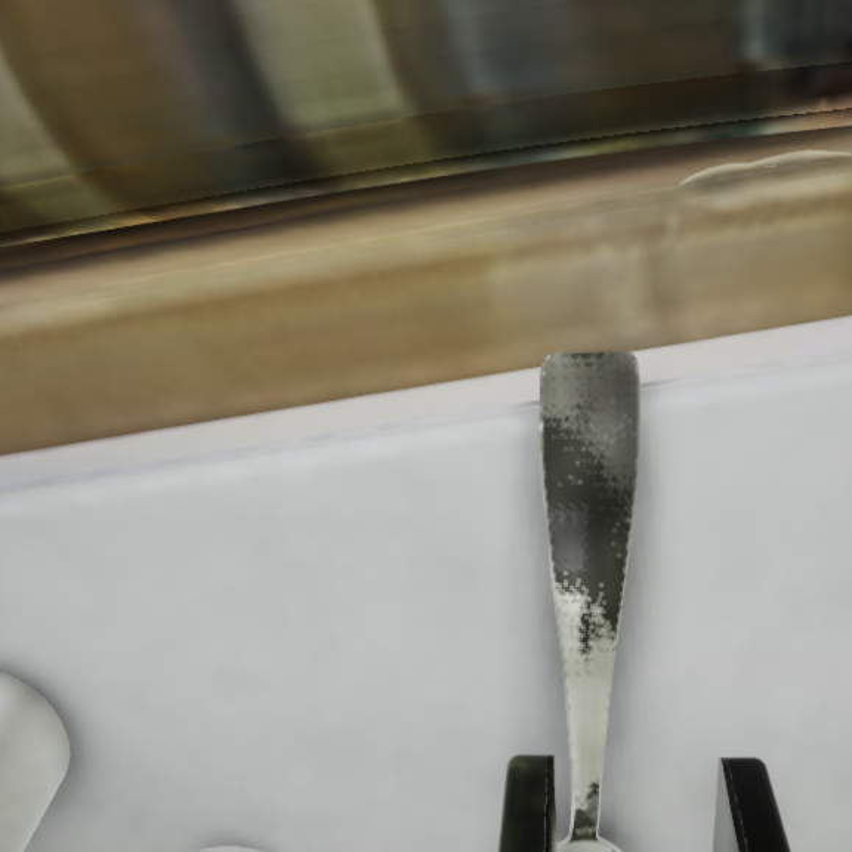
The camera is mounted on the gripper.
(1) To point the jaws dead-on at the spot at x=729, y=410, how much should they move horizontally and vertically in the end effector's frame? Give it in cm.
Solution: 1.7 centimetres right and 5.5 centimetres up
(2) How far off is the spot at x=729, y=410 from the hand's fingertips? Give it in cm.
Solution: 6.5 centimetres
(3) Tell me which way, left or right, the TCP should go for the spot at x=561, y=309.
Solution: Left
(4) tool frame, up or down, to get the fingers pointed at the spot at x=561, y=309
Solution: Up
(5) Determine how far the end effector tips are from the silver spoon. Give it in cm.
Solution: 3.4 centimetres
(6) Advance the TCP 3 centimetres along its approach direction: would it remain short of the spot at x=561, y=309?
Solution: Yes
